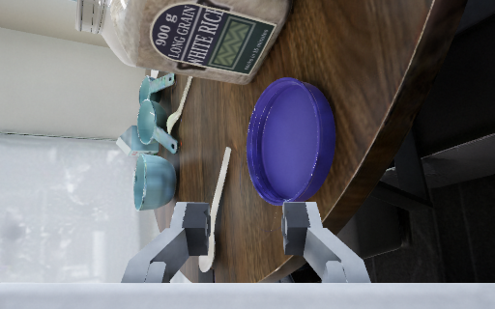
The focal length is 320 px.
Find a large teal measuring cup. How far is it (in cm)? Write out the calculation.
Pixel: (152, 195)
Edge pixels: (154, 155), (154, 209)
Size in pixels = 209 − 155 = 54 px
True size ≈ 8.4 cm
Depth = focal length × true size / size in pixels = 320 × 8.4 / 54 = 49.8 cm
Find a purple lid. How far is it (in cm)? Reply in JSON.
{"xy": [302, 112], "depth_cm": 23.8}
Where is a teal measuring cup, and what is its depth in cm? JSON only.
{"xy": [151, 134], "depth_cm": 61.2}
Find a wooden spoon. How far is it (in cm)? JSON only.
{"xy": [205, 263], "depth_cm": 37.5}
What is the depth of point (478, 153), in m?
0.653
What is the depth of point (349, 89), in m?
0.201
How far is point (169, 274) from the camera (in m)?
0.129
